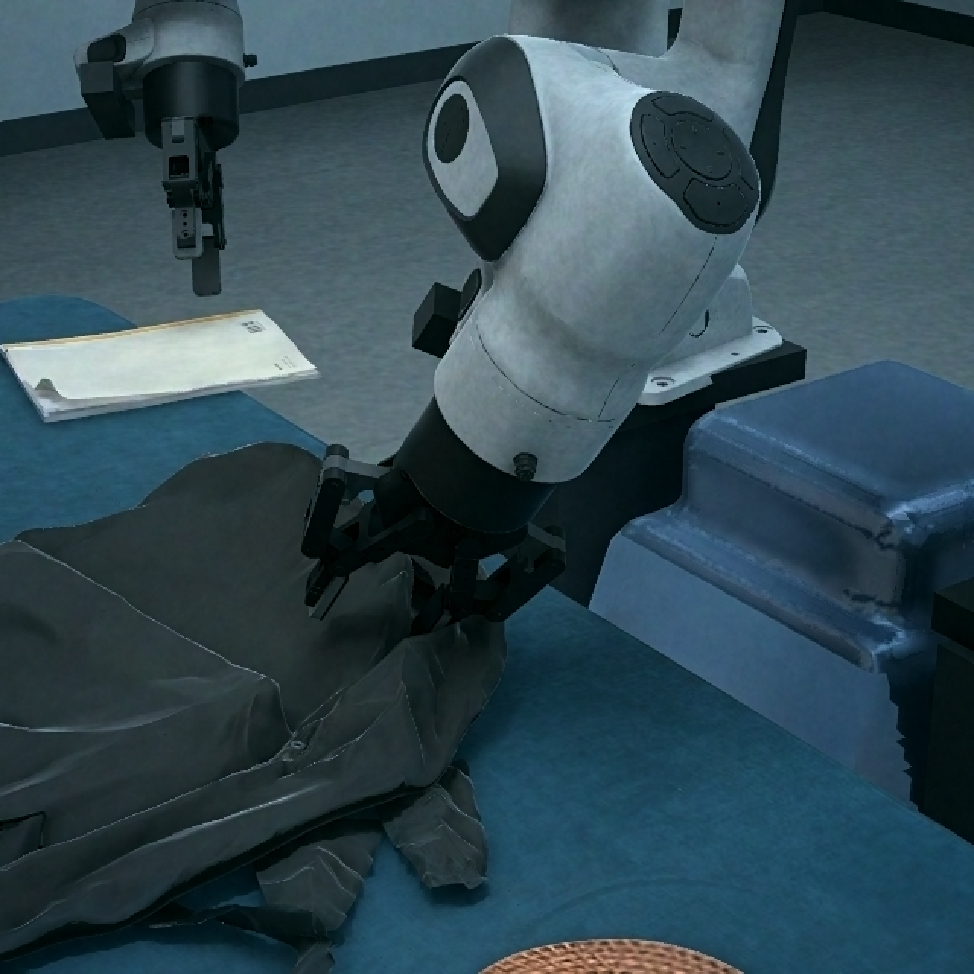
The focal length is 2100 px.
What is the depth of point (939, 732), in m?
1.192
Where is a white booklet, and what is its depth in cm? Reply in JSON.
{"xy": [90, 384], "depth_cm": 151.7}
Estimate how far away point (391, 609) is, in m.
1.120
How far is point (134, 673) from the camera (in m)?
1.103
